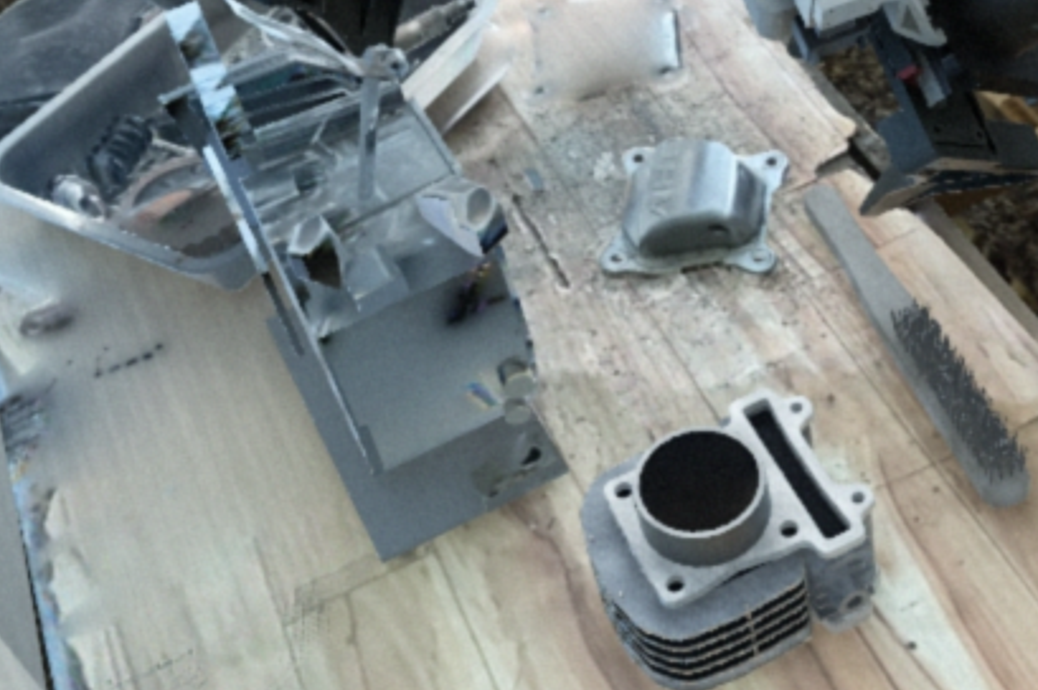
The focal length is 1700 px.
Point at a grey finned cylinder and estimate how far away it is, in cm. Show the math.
Position in the image: (749, 521)
Endpoints: (604, 609), (859, 482)
Span in the image = √((859 - 604)² + (609 - 482)²) = 285 px
True span ≈ 12.8 cm
Depth = focal length · true span / span in the image = 1700 · 12.8 / 285 = 76.4 cm
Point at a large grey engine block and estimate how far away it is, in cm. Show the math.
Position in the image: (397, 206)
Endpoints: (268, 291), (484, 187)
Span in the image = √((484 - 268)² + (291 - 187)²) = 240 px
True span ≈ 10.6 cm
Depth = focal length · true span / span in the image = 1700 · 10.6 / 240 = 75.1 cm
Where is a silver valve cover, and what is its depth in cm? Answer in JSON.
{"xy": [671, 219], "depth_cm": 95.2}
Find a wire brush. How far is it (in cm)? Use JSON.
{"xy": [935, 371], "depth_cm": 86.1}
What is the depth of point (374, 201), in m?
0.780
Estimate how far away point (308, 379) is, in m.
0.939
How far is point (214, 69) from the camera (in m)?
0.804
